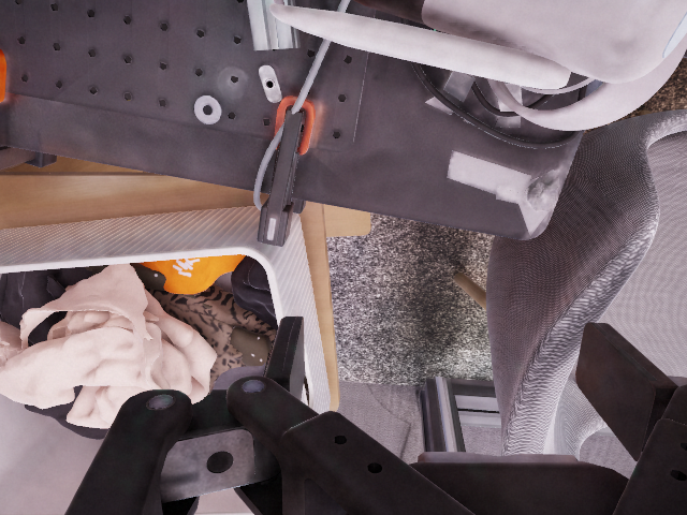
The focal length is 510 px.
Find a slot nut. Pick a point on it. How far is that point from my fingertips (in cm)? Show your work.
Where the fingertips would meet: pixel (435, 328), depth ≈ 17.1 cm
Slot nut: pixel (271, 74), depth ≈ 35.0 cm
Ahead = object depth - fingertip depth = 35.0 - 17.1 = 17.9 cm
Right of the fingertips ≈ -8.1 cm
Down from the fingertips ≈ -14.8 cm
Total distance = √(ahead² + right² + down²) = √(17.9² + (-8.1)² + (-14.8)²) = 24.6 cm
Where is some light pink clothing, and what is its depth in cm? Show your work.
Position in the image: (102, 321)
Edges: (11, 399), (181, 320)
Apparent size = √((181 - 11)² + (399 - 320)²) = 187 px
True size ≈ 18.1 cm
Distance = focal length × true size / apparent size = 510 × 18.1 / 187 = 49.4 cm
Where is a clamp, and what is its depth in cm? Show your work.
Position in the image: (283, 165)
Edges: (276, 245), (299, 111)
Apparent size = √((299 - 276)² + (245 - 111)²) = 136 px
True size ≈ 9.4 cm
Distance = focal length × true size / apparent size = 510 × 9.4 / 136 = 35.2 cm
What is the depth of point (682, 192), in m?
0.683
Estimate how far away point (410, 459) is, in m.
1.541
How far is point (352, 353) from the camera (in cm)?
141.0
